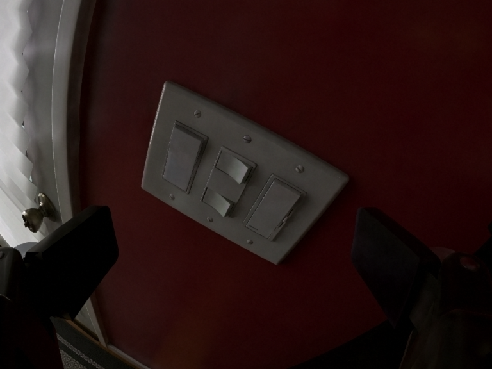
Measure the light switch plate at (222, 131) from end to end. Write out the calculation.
Real size: about 16.7 cm
Endpoints: (152, 130), (316, 222)
Size in the image = sqrt((316 - 152)^2 + (222 - 130)^2) = 188 px
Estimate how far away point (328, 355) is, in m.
0.259
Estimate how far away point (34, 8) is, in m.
0.192
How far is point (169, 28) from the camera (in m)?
0.173
